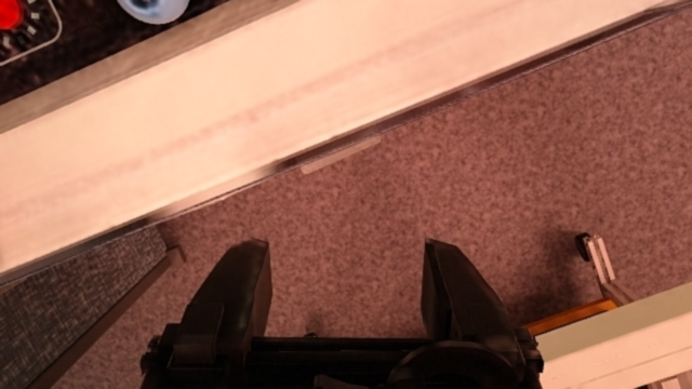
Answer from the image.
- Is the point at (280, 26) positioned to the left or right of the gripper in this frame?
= left
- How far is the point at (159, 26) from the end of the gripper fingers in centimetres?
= 10
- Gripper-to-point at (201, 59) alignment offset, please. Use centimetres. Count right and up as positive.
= (-5, +6)
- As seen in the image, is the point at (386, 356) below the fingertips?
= yes
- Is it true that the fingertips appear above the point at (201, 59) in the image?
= no
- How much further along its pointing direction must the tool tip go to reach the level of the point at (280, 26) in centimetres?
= 4
